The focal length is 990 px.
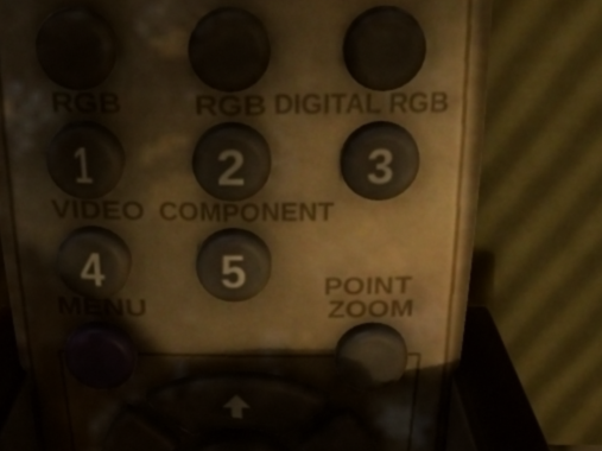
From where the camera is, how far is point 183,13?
0.286 feet

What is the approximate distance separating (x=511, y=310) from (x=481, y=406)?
0.047m

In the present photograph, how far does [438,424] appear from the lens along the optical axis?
0.345 feet

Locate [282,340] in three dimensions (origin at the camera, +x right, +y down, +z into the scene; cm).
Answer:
(-0.2, 1.2, 10.0)

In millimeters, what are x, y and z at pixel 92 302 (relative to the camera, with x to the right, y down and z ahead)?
(-21, 8, 99)

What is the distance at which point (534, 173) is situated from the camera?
5.22 inches

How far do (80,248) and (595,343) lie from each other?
0.082m

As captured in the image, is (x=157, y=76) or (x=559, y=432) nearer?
(x=157, y=76)

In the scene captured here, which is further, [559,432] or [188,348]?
[559,432]

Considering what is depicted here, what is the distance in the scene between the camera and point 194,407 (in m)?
0.101

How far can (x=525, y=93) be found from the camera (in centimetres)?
12.8

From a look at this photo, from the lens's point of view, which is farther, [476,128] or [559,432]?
[559,432]

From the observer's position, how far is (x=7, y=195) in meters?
0.095

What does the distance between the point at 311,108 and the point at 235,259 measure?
1.6cm

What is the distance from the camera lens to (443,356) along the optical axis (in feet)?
0.334

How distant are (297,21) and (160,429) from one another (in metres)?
0.045

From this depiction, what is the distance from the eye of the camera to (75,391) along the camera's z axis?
10.3cm

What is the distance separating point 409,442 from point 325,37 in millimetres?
44

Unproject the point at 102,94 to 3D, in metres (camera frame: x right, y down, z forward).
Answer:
(-0.018, -0.012, 0.090)

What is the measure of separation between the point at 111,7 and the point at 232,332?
3.4 centimetres

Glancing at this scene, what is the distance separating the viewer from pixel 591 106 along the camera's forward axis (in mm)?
129
